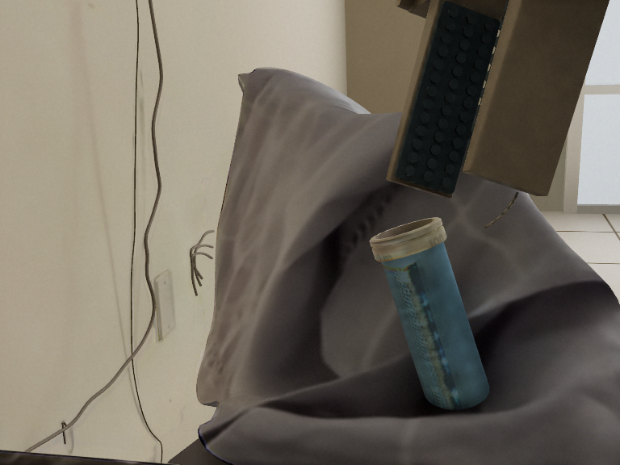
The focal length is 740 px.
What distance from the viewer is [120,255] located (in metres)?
1.22

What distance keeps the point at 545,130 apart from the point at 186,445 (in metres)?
1.47

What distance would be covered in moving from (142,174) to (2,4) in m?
0.45

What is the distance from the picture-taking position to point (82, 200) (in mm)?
1093

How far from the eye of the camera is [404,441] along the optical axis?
0.20m

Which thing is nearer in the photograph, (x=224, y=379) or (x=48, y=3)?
(x=224, y=379)

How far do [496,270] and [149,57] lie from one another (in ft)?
3.94

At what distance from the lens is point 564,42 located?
0.17 metres

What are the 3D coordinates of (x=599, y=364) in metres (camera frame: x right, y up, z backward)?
(0.073, -0.033, -0.187)

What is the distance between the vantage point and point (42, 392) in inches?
39.20

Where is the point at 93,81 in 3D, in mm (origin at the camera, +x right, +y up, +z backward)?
(-326, 228, -1117)

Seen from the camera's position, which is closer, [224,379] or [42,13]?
[224,379]

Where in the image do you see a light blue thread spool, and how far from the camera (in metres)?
(429, 265), 0.193 metres

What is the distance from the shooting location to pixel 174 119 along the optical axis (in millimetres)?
1437

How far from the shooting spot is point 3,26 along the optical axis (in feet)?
2.94

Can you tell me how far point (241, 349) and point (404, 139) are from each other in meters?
0.19

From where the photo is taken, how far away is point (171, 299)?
143.8cm

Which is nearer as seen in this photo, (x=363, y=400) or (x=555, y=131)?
(x=555, y=131)
